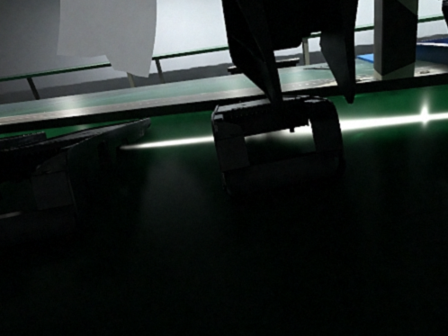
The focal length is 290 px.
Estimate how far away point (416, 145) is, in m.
0.219
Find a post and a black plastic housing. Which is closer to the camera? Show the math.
Post: pixel (396, 62), depth ≈ 36.0 cm
Black plastic housing: pixel (230, 149), depth ≈ 17.2 cm
Comparison: 17.2 < 36.0
Closer to the camera: black plastic housing
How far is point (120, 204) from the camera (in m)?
0.197
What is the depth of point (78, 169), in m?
0.172
